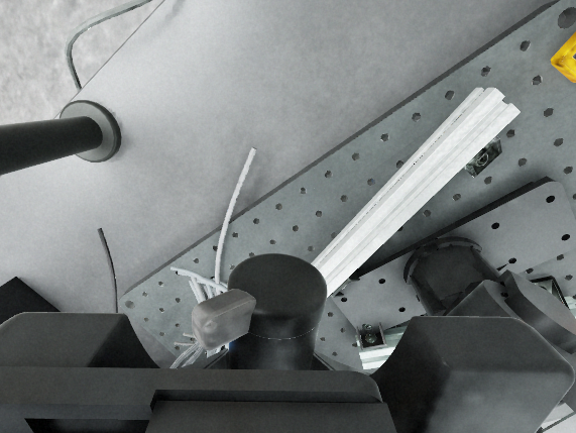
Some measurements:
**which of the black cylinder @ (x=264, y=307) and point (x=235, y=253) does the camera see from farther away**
point (x=235, y=253)

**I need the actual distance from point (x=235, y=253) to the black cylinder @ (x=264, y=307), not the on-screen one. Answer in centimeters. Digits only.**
18.7

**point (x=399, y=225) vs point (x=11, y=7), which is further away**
point (x=11, y=7)

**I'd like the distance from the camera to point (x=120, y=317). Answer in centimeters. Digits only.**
4.7

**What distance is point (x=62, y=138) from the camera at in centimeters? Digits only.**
20.7

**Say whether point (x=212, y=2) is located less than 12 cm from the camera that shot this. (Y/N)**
N

